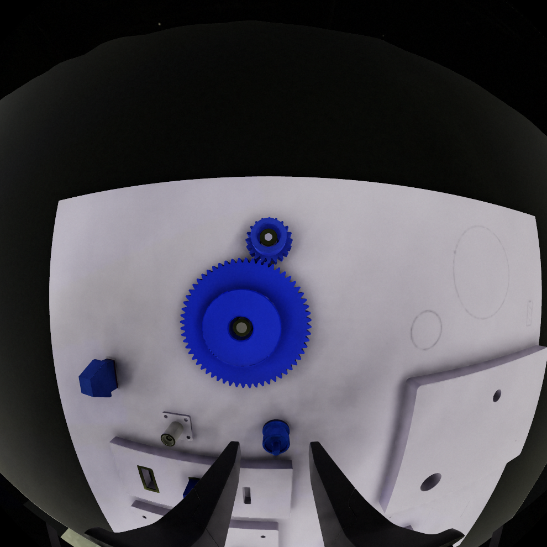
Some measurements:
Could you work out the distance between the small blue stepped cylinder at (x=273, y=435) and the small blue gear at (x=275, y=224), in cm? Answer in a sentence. I get 9.9 centimeters.
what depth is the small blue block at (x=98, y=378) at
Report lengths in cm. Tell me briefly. 10.0 centimeters, roughly.
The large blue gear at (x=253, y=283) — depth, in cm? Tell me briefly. About 11.2 centimeters.
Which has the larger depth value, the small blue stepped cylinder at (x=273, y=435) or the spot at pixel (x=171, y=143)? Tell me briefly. Farther: the spot at pixel (x=171, y=143)
